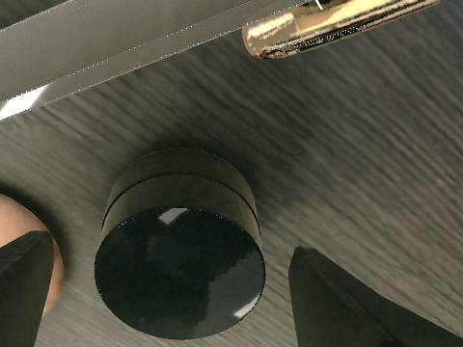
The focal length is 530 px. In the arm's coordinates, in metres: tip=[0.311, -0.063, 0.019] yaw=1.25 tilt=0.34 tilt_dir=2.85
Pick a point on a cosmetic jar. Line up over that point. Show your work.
Cosmetic jar: at (225, 171)
Where the gripper would land: (174, 189)
Error right in the picture ≈ 0.014 m
Error up in the picture ≈ 0.011 m
Picture right, in the arm's axes = (cos(yaw), sin(yaw)) = (cos(1.25), sin(1.25)) = (0.315, 0.949)
Picture up, in the arm's axes = (-sin(yaw), cos(yaw)) = (-0.949, 0.315)
Move = error right · picture right + error up · picture up = 0.014 · (0.315, 0.949) + 0.011 · (-0.949, 0.315) = (-0.006, 0.017) m
New position = tip + move = (0.311, -0.063) + (-0.006, 0.017) = (0.305, -0.046) m
Distance to move = √((-0.006)² + 0.017²) = 0.018 m
Lined up before moving (within 0.02 m)? 0.018 < 0.02, so yes
